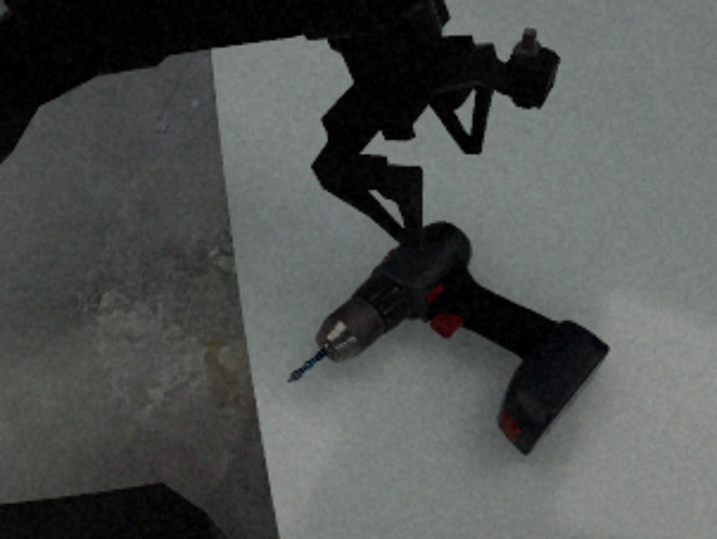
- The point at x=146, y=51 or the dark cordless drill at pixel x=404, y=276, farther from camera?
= dark cordless drill at pixel x=404, y=276
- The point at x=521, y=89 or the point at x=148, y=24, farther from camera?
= point at x=148, y=24
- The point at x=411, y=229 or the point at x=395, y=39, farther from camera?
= point at x=411, y=229
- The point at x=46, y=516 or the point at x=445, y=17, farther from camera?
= point at x=46, y=516
